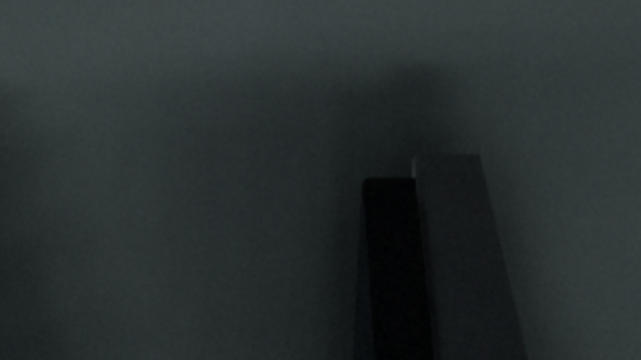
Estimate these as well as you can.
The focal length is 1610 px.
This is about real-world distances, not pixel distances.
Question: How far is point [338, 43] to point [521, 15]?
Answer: 1.3 cm

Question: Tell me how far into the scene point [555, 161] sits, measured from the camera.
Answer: 12.0 cm

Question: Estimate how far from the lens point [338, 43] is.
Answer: 11.7 cm

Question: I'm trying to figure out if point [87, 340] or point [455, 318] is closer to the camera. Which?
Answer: point [455, 318]

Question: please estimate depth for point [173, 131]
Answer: 11.8 cm

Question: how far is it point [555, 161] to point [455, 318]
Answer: 3.9 cm

